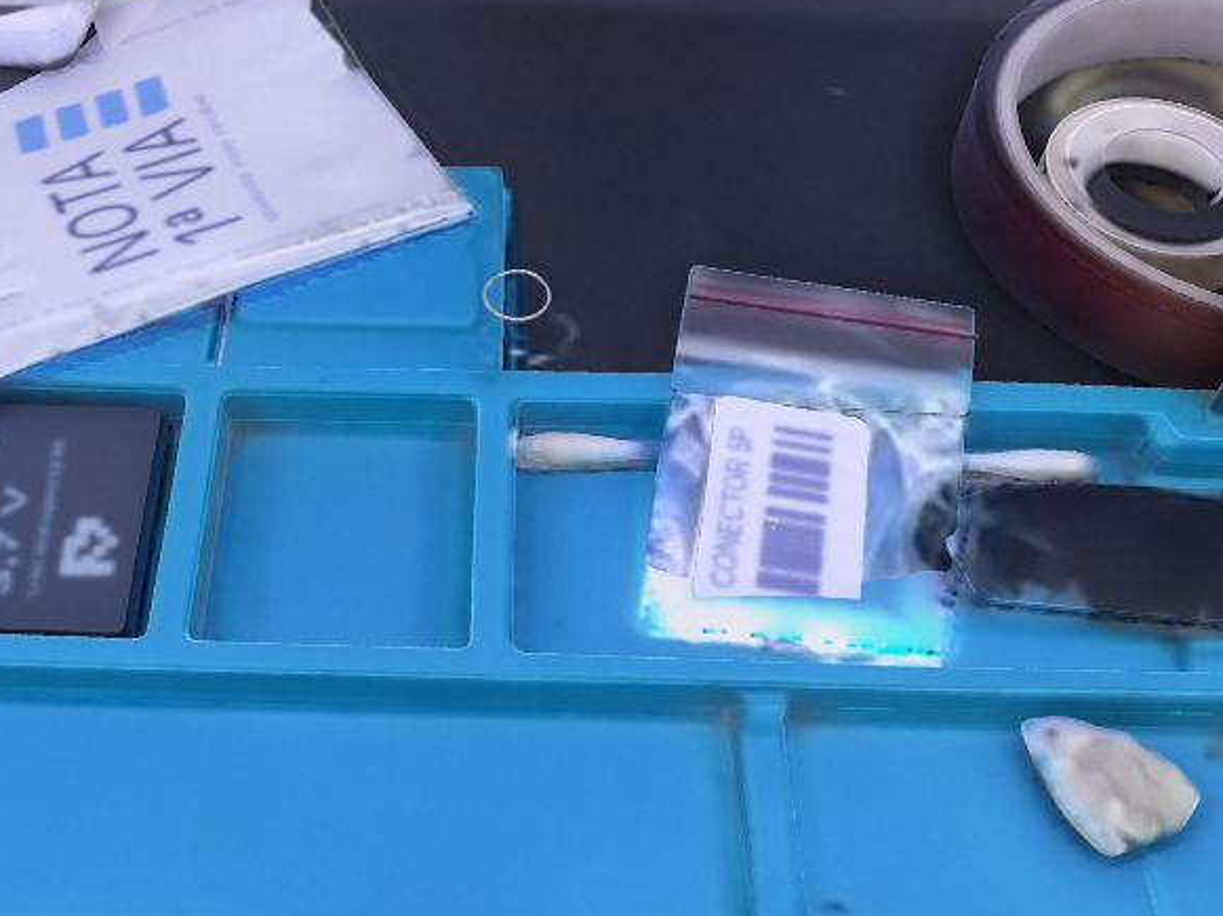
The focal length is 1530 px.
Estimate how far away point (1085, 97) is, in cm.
27.5
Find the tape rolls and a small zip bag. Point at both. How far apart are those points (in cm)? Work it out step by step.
Tape rolls: pixel (1217, 9), depth ~ 27.2 cm
Small zip bag: pixel (763, 470), depth ~ 21.4 cm
Difference in the image plane ~ 12.5 cm
Depth difference = 27.2 - 21.4 = 5.8 cm
Straight-line distance = sqrt(difference in the image plane**2 + depth difference**2) = sqrt(12.5**2 + 5.8**2) = 13.8 cm
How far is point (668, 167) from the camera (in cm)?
26.3
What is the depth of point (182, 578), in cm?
19.9
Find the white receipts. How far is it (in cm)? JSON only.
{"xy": [72, 217], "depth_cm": 24.0}
